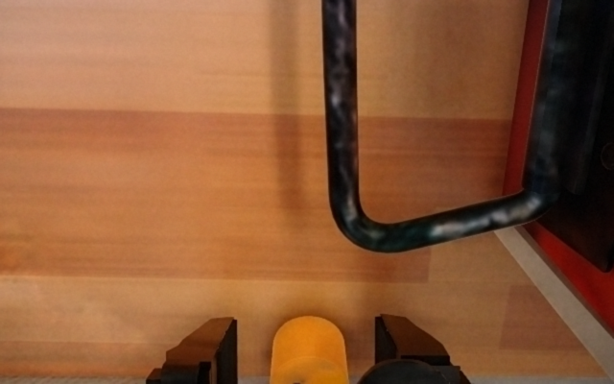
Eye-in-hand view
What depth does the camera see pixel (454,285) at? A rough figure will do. approx. 19 cm
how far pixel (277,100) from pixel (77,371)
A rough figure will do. approx. 14 cm
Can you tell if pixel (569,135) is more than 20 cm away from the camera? no
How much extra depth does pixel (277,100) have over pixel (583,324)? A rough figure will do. approx. 5 cm
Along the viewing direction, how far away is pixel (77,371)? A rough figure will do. approx. 21 cm
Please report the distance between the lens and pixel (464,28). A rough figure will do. approx. 16 cm
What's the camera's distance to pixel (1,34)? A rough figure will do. approx. 16 cm
